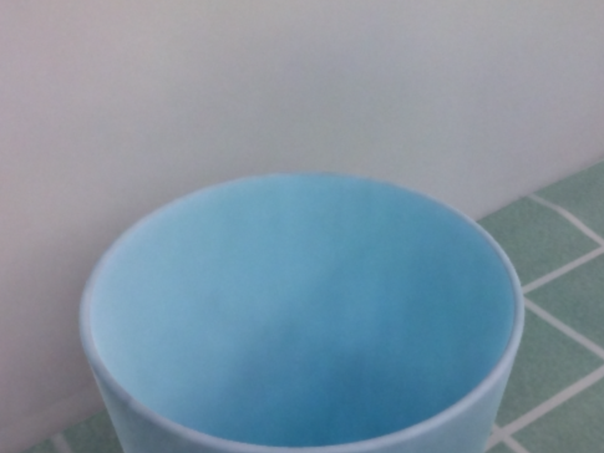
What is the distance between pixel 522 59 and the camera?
0.28 meters

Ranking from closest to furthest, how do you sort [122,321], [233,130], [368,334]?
1. [122,321]
2. [368,334]
3. [233,130]

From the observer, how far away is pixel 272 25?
0.21 m

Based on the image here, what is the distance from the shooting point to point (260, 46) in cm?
21.3

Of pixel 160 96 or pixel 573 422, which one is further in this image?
pixel 573 422

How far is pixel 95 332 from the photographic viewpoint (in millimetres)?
141

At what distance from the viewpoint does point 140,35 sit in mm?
191

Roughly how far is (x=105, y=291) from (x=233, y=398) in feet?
0.18

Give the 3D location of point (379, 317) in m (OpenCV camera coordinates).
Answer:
(0.017, 0.020, 0.186)

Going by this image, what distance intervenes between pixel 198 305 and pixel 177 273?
11 millimetres

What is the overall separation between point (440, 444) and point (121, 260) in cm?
6.9

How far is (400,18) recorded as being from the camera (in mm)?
238

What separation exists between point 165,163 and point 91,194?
20mm

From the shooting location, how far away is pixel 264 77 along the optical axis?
218mm

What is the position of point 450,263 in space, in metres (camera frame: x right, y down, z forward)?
(0.029, 0.007, 0.166)

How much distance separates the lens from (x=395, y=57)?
24.4cm

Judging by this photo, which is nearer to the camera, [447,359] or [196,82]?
[447,359]
